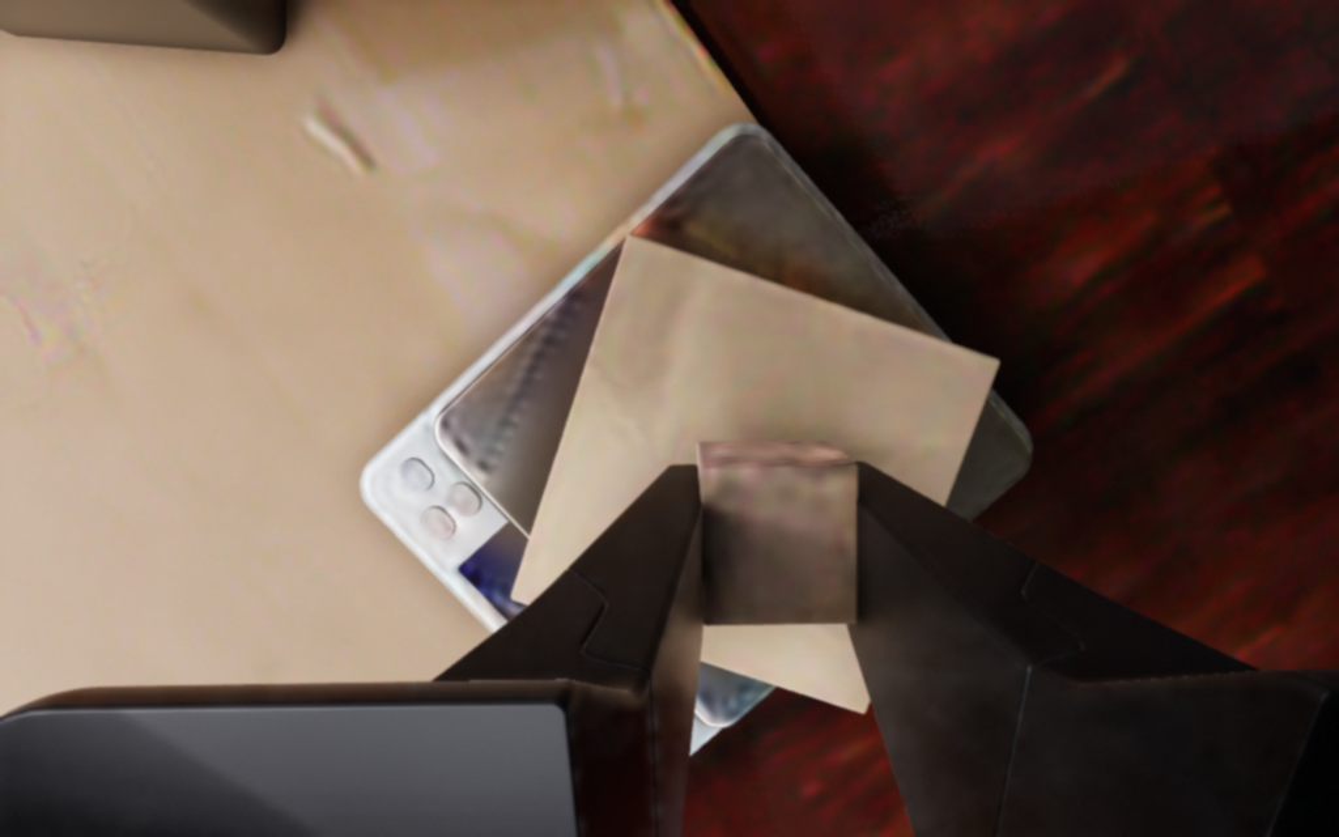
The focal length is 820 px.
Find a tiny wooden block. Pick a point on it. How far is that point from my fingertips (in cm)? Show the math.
Where the fingertips would meet: at (752, 500), depth ~ 11.1 cm
Tiny wooden block: at (793, 493), depth ~ 9.4 cm
Forward = object depth - fingertip depth = 9.4 - 11.1 = -1.7 cm
Right of the fingertips ~ 0.3 cm
Down from the fingertips ~ -0.3 cm
Distance = sqrt(forward**2 + right**2 + down**2) = sqrt((-1.7)**2 + 0.3**2 + (-0.3)**2) = 1.8 cm
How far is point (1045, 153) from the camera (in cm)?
20.3
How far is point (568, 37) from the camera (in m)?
0.195
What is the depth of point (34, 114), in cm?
19.9
